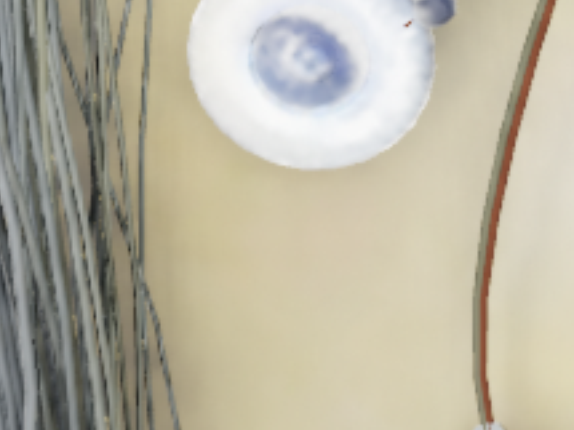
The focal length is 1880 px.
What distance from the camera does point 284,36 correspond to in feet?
0.40

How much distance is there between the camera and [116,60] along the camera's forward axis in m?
0.13

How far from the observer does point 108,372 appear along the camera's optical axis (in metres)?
0.13

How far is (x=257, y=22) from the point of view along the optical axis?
0.12 meters

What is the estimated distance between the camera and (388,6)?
0.12 metres

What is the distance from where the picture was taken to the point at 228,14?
12.2cm

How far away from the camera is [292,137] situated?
0.12m

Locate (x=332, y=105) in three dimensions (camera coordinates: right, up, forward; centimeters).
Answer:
(0.3, 0.7, 12.4)

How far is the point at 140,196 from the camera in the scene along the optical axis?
0.423 ft

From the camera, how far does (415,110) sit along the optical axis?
4.85 inches
